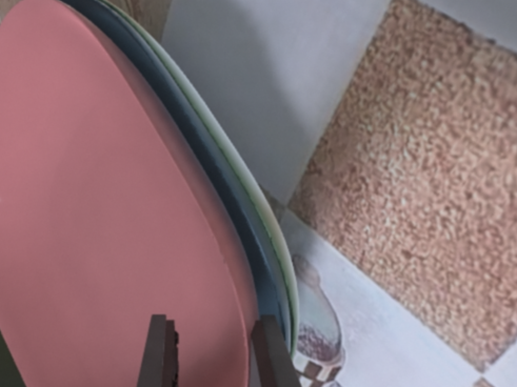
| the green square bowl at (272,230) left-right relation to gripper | right |
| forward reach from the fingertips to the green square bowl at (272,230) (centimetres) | 1.0 |
